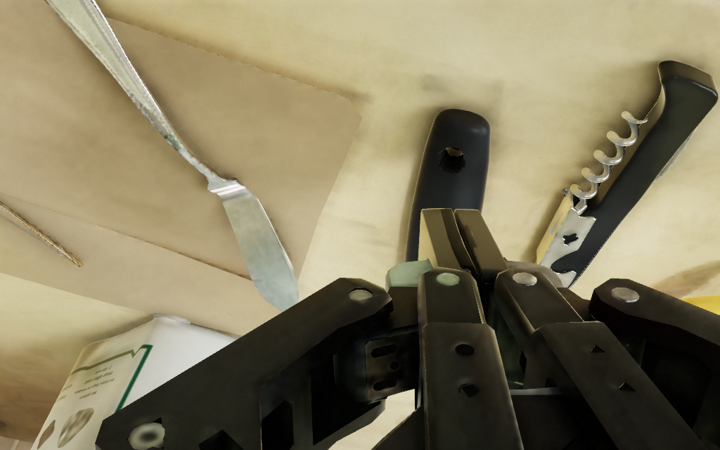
Q1. What do the fingertips have to move, sideways, up/down and forward/back, to reach the silver butter knife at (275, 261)?
A1. Left: 2.3 inches, down: 2.2 inches, forward: 3.8 inches

Q2. How far left/right must the TCP travel to sit in line with the black corkscrew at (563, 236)?
A2. Right: 2.3 inches

Q3. What distance along the pointing axis separates the jaws from the black corkscrew?
A3. 2.6 inches

Q4. Quick one: depth of the point at (98, 22)?
A4. 7.9 inches

Q5. What about the point at (79, 96), within 8 inches of the jaw tips? Yes or no?
A5. Yes

Q6. how far sideways is the point at (81, 204) from the tool tip
A6. Left: 5.9 inches

Q7. The point at (98, 22) — how much sideways and how much up or down to line up?
A7. Left: 4.2 inches, up: 2.0 inches

